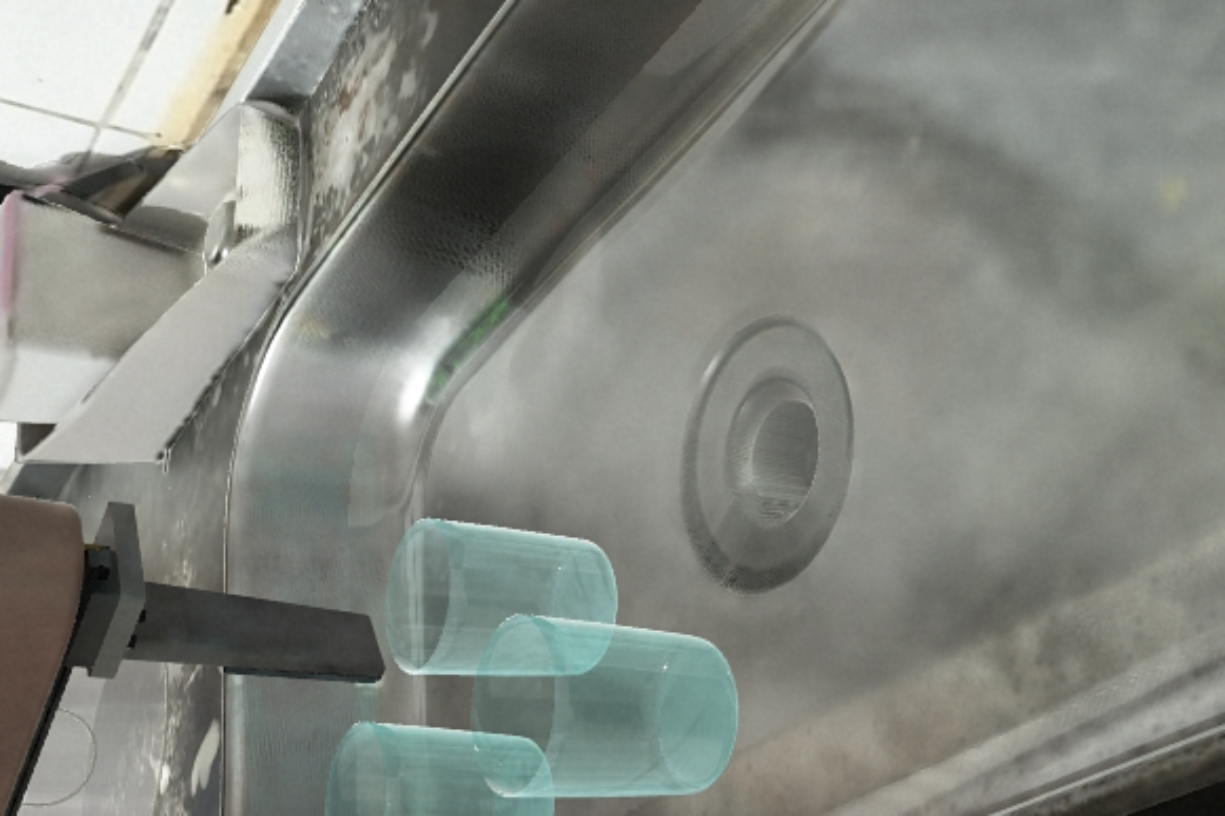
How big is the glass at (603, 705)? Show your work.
Physical span ≈ 8.7 cm
Endpoints: (472, 705), (737, 705)
Span in the image = 737 − 472 = 265 px
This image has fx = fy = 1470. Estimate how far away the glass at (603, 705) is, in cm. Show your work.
Distance from the camera = focal length × physical span ÷ span in the image = 1470 × 8.7 ÷ 265 = 48.3 cm
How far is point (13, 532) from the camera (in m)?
0.347
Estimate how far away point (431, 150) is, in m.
0.602
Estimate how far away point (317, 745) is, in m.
0.648
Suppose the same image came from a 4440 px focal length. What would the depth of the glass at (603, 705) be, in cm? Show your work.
Distance from the camera = focal length × physical span ÷ span in the image = 4440 × 8.7 ÷ 265 = 145.8 cm
